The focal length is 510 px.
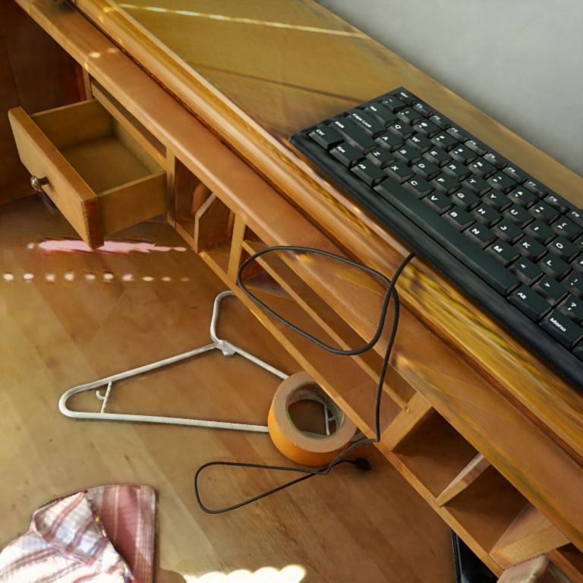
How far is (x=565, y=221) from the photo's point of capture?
36.1cm

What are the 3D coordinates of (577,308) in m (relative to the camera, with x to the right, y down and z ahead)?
(0.177, 0.011, 0.313)

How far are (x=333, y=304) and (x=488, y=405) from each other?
0.132 m

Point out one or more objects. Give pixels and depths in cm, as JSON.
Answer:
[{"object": "black keyboard", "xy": [497, 237], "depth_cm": 34.7}, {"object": "white hanger", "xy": [228, 351], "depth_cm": 75.6}, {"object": "black cable", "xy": [358, 463], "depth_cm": 66.5}]

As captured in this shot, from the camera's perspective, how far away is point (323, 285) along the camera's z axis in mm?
394

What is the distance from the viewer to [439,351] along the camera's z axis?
0.360m

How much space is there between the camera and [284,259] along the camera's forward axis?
41.9 centimetres

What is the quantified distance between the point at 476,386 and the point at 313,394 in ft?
1.290

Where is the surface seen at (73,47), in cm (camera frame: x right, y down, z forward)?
(-23.7, -26.5, 54.9)

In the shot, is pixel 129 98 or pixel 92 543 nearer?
pixel 129 98

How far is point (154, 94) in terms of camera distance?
50.1 cm

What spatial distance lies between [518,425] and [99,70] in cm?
51.2

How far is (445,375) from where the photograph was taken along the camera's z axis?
35.3 cm

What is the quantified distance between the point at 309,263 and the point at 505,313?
0.502ft

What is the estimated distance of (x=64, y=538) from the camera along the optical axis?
0.554 m

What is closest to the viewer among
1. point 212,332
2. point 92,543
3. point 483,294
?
point 483,294

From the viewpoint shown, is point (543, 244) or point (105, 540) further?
point (105, 540)

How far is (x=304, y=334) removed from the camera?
0.346m
